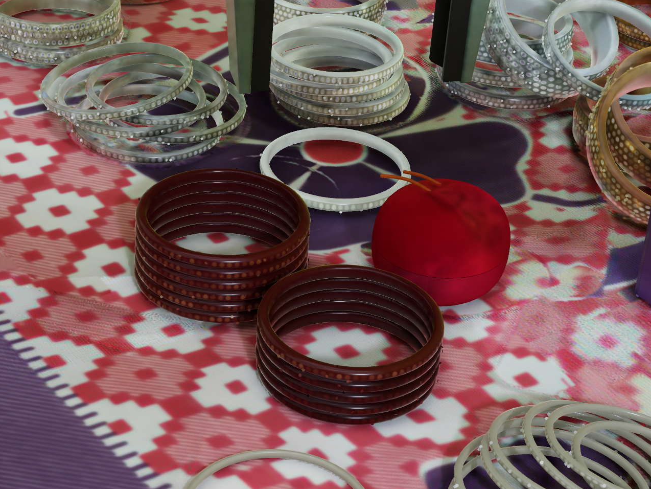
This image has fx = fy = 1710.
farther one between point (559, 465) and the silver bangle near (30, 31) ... The silver bangle near (30, 31)
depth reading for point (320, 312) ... 63.3 cm
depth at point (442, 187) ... 64.8 cm
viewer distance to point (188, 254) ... 61.7 cm
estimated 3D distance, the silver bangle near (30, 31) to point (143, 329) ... 21.3 cm
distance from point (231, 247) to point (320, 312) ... 6.2 cm
